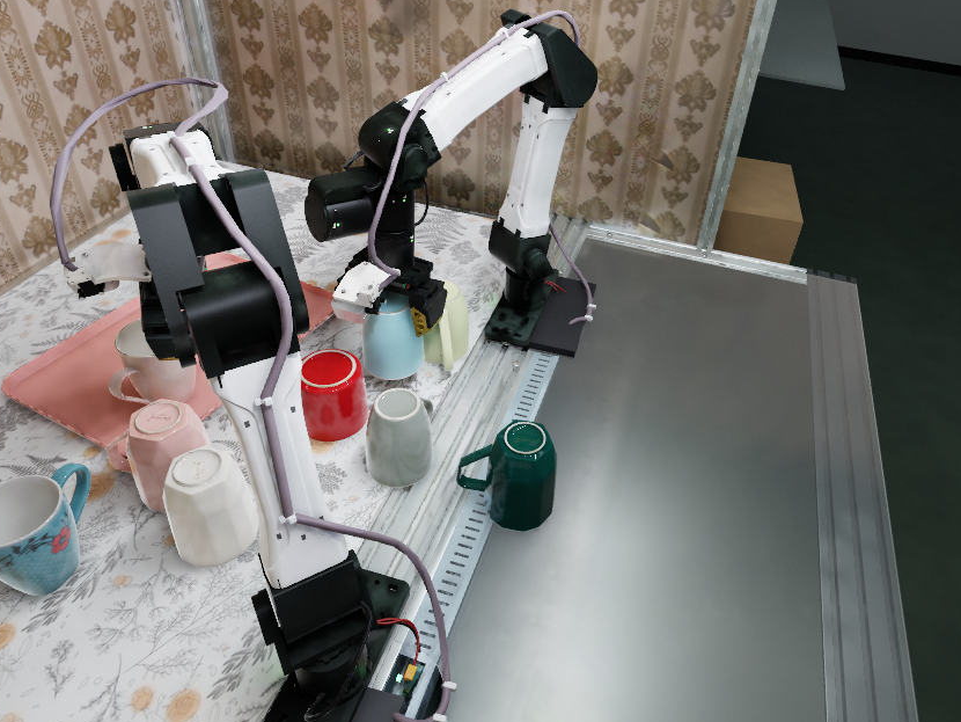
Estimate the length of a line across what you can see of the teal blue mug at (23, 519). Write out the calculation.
True span ~ 10.6 cm
Edges: (14, 588), (30, 475)
Span in pixels = sqrt((30 - 14)**2 + (588 - 475)**2) = 114 px
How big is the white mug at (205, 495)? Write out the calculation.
True span ~ 12.8 cm
Edges: (190, 450), (227, 561)
Span in pixels = sqrt((227 - 190)**2 + (561 - 450)**2) = 117 px
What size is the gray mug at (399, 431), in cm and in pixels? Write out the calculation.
True span ~ 12.0 cm
Edges: (399, 388), (399, 487)
Span in pixels = 487 - 388 = 99 px
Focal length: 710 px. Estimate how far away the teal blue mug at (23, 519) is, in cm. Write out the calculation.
Distance = focal length * true span / span in pixels = 710 * 10.6 / 114 = 66.0 cm
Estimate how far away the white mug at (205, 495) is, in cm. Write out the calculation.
Distance = focal length * true span / span in pixels = 710 * 12.8 / 117 = 77.7 cm
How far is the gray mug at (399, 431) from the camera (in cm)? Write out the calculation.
Distance = focal length * true span / span in pixels = 710 * 12.0 / 99 = 86.1 cm
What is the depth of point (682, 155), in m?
1.273
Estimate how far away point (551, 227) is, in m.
1.203
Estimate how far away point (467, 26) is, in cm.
124.2
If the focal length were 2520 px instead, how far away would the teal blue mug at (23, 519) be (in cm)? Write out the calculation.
Distance = focal length * true span / span in pixels = 2520 * 10.6 / 114 = 234.3 cm
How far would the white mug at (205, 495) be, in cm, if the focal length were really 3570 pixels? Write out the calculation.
Distance = focal length * true span / span in pixels = 3570 * 12.8 / 117 = 390.6 cm
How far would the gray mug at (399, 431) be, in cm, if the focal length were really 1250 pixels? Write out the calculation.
Distance = focal length * true span / span in pixels = 1250 * 12.0 / 99 = 151.5 cm
